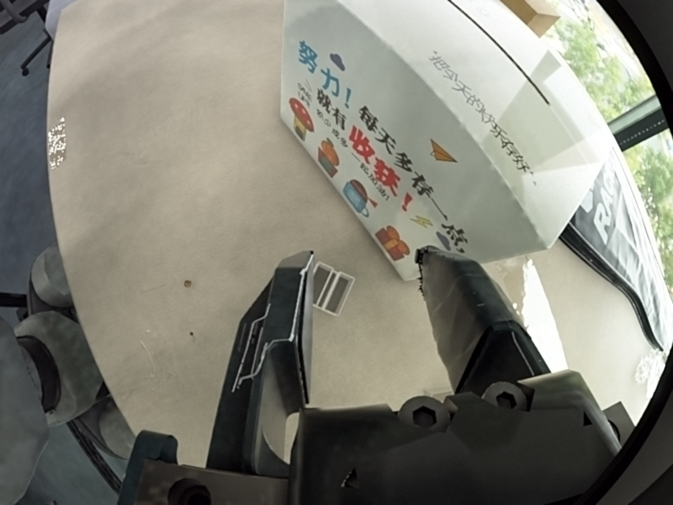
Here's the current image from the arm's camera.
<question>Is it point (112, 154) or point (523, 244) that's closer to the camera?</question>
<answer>point (523, 244)</answer>
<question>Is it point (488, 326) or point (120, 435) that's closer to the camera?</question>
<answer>point (488, 326)</answer>
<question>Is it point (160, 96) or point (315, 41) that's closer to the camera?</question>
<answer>point (315, 41)</answer>
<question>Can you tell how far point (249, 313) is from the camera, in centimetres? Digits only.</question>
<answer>6.9</answer>
